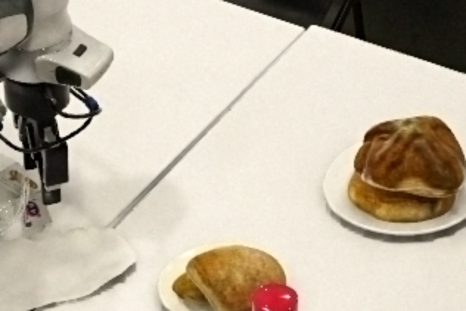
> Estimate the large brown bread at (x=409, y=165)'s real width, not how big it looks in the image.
0.12 m.
